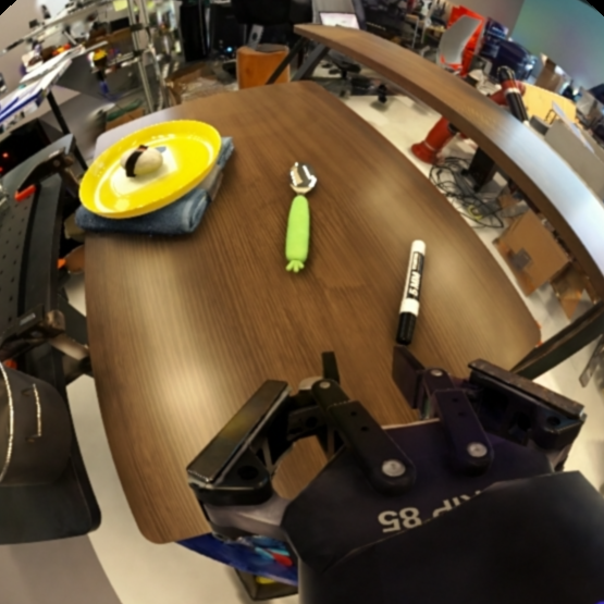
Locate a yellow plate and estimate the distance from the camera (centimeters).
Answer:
[148,190], 27.8 centimeters

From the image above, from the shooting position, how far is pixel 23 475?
4.04 inches

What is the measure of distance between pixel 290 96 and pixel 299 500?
58.2 cm

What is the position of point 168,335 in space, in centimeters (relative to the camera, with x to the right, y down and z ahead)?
(-11.7, 2.9, 23.5)

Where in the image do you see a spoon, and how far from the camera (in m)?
[299,216], 0.279 m

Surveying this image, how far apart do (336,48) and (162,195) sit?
328mm

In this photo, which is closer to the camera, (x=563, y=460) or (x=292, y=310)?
(x=563, y=460)

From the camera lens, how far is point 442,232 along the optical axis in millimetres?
309

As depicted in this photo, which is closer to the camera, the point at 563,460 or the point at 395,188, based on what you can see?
the point at 563,460

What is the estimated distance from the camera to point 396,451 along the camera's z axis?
0.07 meters

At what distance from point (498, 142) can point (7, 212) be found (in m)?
0.60

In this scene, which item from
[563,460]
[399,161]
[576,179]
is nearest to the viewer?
[563,460]

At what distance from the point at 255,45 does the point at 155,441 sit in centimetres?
190.9

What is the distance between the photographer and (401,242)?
29.6 centimetres

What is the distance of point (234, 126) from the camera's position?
15.33 inches

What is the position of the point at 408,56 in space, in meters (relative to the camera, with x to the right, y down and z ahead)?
(0.161, -0.376, 0.313)

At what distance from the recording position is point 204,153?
312mm

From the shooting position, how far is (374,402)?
0.22 m

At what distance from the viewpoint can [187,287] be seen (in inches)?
10.14
